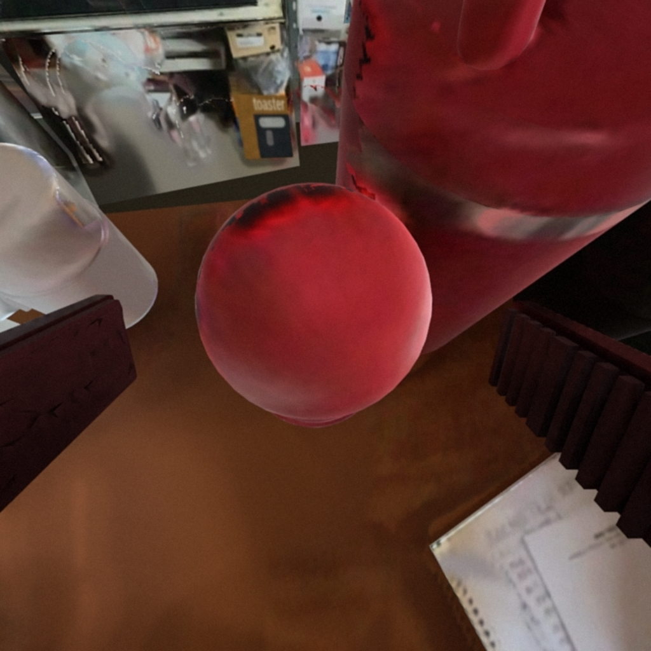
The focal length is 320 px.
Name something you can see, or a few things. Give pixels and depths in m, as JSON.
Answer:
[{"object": "red thermos", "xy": [479, 248], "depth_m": 0.111}, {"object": "red container", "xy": [344, 302], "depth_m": 0.070}]

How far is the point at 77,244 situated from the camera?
0.18 meters

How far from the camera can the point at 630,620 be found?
0.709 ft

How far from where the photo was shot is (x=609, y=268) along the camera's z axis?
0.580 ft

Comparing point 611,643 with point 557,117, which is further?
point 611,643

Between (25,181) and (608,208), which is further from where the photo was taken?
(25,181)

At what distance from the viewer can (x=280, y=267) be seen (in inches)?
2.76

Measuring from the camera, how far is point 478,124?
0.08 meters

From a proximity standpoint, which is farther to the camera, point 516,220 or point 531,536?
point 531,536

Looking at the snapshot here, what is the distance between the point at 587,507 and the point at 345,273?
11.60 inches

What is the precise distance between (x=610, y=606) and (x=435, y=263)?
28.1 cm

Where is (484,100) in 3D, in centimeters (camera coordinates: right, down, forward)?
(3.6, -5.2, 7.3)

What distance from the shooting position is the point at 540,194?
0.09m

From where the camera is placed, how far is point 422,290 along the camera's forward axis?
3.28 inches

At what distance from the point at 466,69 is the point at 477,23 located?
0.01 metres

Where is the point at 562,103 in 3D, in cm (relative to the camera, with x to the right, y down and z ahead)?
(5.2, -4.9, 7.0)

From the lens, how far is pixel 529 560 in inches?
8.91

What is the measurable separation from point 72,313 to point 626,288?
0.792 feet
